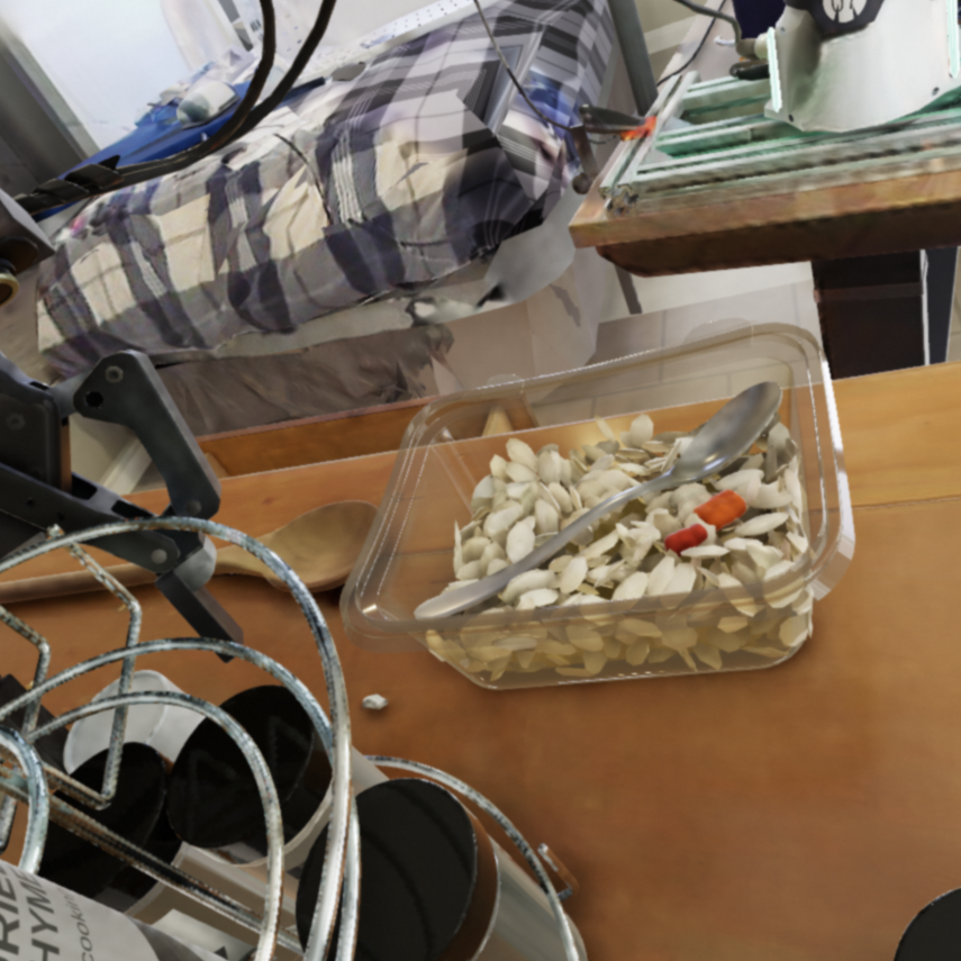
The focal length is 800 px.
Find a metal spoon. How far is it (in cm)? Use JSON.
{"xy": [748, 423], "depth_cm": 32.4}
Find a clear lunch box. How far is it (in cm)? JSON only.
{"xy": [764, 622], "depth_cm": 26.5}
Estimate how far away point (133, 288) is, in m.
1.948
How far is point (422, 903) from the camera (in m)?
0.171
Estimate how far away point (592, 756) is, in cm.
29.4
